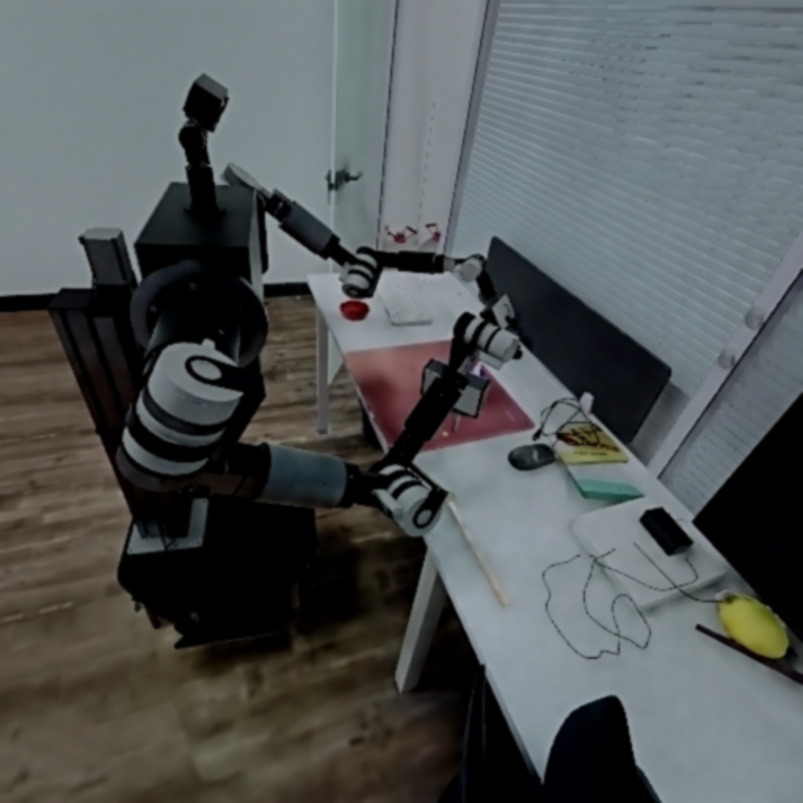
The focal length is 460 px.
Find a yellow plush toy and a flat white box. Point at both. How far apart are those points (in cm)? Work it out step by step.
Yellow plush toy: pixel (770, 637), depth ≈ 75.3 cm
Flat white box: pixel (593, 530), depth ≈ 91.7 cm
Difference in the image plane ≈ 25.7 cm
Depth difference = 91.7 - 75.3 = 16.4 cm
Straight-line distance = sqrt(difference in the image plane^2 + depth difference^2) = sqrt(25.7^2 + 16.4^2) = 30.5 cm
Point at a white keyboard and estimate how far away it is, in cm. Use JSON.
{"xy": [397, 290], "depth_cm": 167.4}
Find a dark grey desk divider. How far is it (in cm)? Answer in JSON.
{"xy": [570, 325], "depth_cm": 127.6}
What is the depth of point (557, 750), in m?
0.438
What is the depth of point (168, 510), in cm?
118.5
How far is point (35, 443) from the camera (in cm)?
191.7
